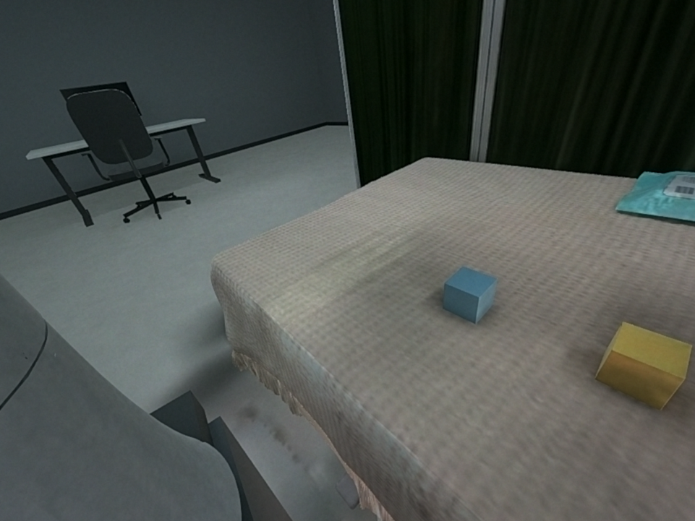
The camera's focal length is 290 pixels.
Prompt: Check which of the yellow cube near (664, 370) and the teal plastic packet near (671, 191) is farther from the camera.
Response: The more distant is the teal plastic packet.

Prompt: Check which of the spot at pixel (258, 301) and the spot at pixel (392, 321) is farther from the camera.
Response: The more distant is the spot at pixel (258, 301).

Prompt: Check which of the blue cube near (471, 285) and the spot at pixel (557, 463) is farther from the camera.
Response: The more distant is the blue cube near (471, 285).

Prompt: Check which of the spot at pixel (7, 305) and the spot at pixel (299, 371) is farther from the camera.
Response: The more distant is the spot at pixel (299, 371).

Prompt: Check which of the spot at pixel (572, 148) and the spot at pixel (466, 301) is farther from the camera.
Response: The more distant is the spot at pixel (572, 148).

